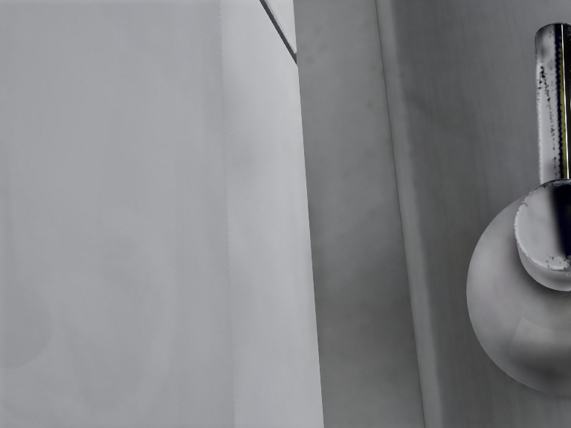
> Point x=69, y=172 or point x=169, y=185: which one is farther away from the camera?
I think point x=169, y=185.
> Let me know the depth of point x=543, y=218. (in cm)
22.8 centimetres or so.
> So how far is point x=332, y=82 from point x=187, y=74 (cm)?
roughly 12.3 centimetres
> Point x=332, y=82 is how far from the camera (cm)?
It's roughly 34.0 centimetres from the lens.
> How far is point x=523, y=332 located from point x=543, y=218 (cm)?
Approximately 4.0 centimetres.
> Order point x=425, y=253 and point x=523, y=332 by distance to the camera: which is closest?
That would be point x=523, y=332.
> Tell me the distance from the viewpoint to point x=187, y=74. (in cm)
Roughly 22.5 centimetres from the viewpoint.
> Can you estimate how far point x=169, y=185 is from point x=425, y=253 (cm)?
Close to 12.4 centimetres.
